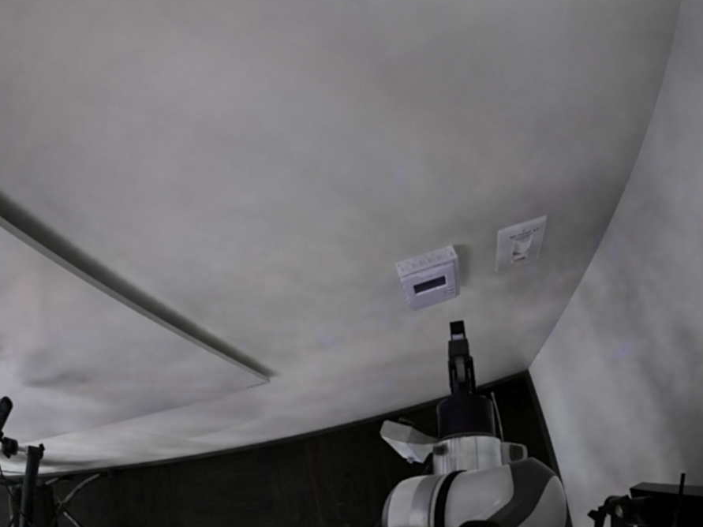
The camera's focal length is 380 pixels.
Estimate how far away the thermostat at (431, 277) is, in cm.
54.4
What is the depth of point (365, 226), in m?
0.42
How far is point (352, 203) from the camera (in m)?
0.38
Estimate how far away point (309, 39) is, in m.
0.22
